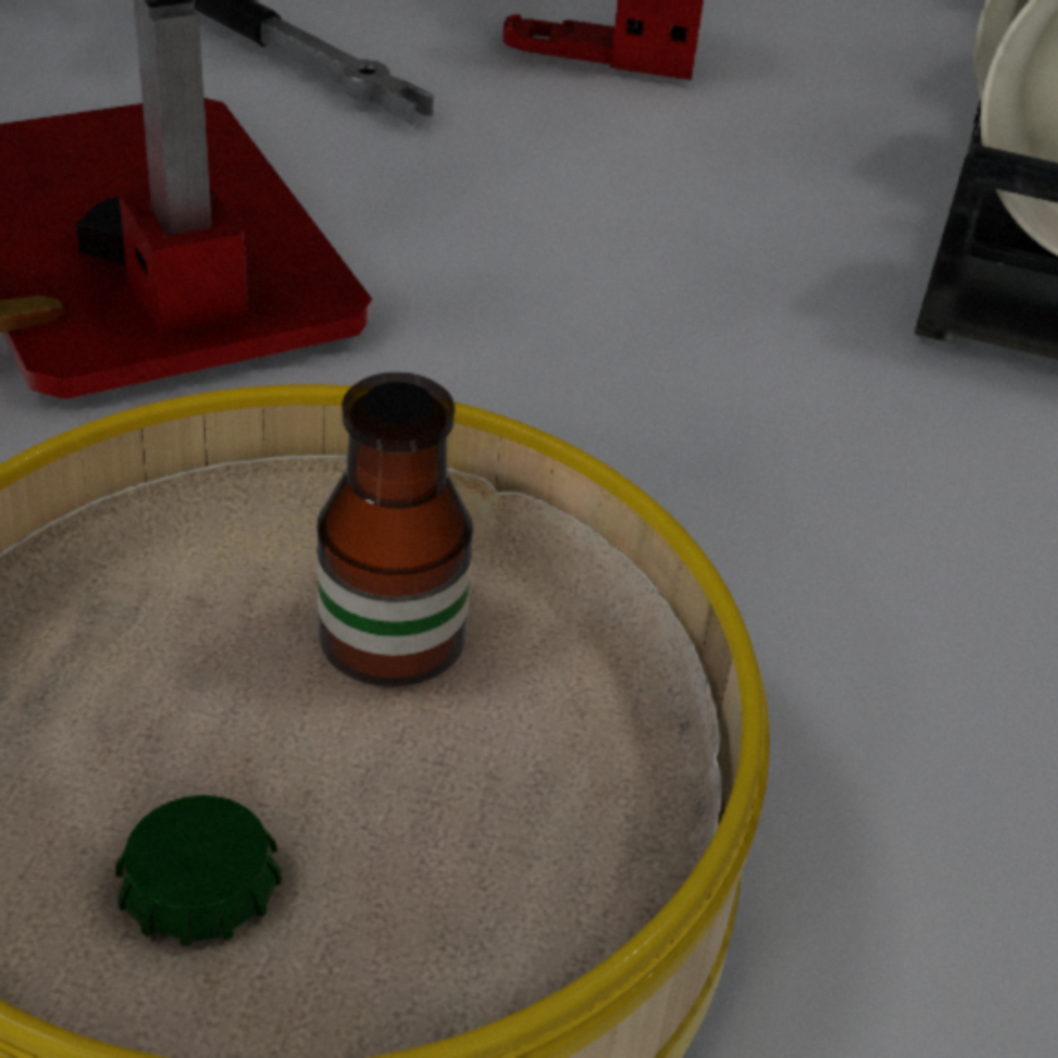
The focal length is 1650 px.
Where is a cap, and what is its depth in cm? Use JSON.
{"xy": [186, 888], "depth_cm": 35.0}
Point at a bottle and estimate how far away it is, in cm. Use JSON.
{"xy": [419, 610], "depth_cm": 39.6}
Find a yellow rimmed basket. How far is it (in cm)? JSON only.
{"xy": [56, 478], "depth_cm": 42.4}
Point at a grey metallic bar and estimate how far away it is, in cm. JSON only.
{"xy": [160, 87], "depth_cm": 50.4}
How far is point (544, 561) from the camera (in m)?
0.454
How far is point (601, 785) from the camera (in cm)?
39.8
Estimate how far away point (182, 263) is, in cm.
53.6
